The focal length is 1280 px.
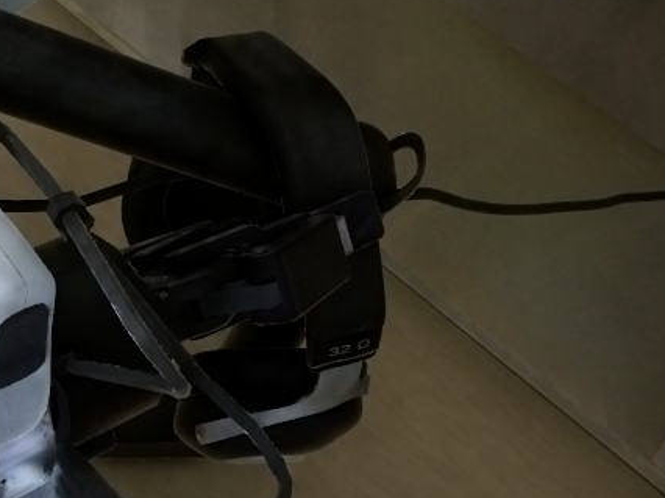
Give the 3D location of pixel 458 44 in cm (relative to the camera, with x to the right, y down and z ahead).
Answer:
(10.2, -16.5, 103.5)

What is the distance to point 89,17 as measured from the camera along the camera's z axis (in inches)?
39.98

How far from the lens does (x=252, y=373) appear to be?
631mm

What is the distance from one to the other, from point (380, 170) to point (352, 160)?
1.46 inches

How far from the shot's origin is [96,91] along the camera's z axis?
54.6 cm

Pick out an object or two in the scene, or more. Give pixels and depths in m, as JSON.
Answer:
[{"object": "cable", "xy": [484, 208], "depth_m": 0.665}]

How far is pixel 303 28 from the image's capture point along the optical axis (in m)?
1.03

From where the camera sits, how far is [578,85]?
1010 mm

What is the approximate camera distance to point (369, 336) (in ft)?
1.96

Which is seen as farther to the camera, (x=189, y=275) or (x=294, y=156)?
(x=294, y=156)

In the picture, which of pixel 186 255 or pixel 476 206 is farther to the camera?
pixel 476 206

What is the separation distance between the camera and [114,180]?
0.94 meters

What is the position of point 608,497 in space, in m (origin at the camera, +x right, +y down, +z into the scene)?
(0.177, 0.159, 0.830)

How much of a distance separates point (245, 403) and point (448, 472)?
0.24m

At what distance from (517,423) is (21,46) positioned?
457 mm

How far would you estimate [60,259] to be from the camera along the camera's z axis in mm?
465

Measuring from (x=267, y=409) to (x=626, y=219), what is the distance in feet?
1.39

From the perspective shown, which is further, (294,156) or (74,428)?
(294,156)
